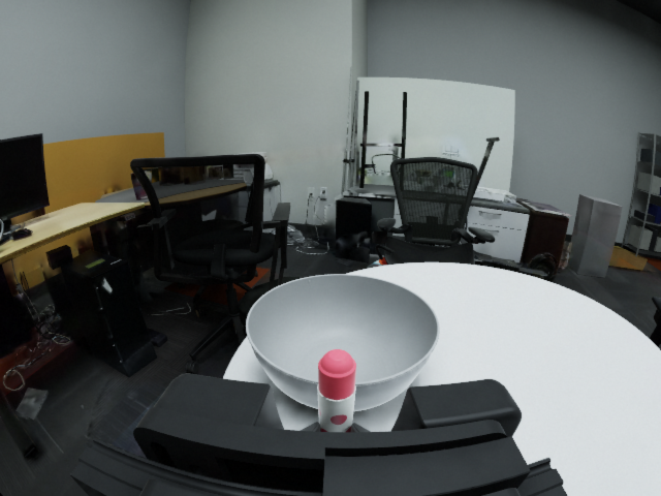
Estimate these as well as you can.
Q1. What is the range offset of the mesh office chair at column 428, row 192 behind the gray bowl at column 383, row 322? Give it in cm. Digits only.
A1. 130.1

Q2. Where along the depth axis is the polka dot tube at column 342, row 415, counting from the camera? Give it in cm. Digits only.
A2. 12.2

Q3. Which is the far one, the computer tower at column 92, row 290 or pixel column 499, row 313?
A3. computer tower at column 92, row 290

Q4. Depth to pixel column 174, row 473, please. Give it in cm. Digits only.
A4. 3.1

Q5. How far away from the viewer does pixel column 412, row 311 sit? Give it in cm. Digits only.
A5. 28.9

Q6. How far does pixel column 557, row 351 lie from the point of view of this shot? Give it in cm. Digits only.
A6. 26.9

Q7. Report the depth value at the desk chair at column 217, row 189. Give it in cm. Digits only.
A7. 109.6

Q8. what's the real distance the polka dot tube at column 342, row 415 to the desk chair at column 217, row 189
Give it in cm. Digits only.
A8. 112.2

